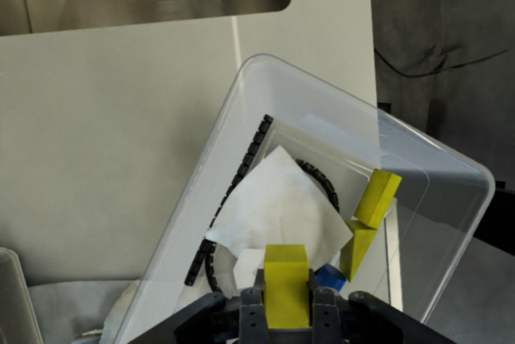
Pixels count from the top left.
the yellow rectangular block at x=381, y=200 vertical offset from gripper line, end-effector frame - up by 5 centimetres
nearest fingertip candidate the white napkin at x=285, y=219 vs the black segmented tube at x=310, y=168 - the white napkin
the black segmented rod at x=258, y=139 relative to gripper - left by 3 centimetres; up by 12 centimetres; forward by 7 centimetres
the yellow rectangular block at x=381, y=200 side relative to gripper (left/right) - right
depth of the yellow rectangular block at x=381, y=200 - 26 centimetres
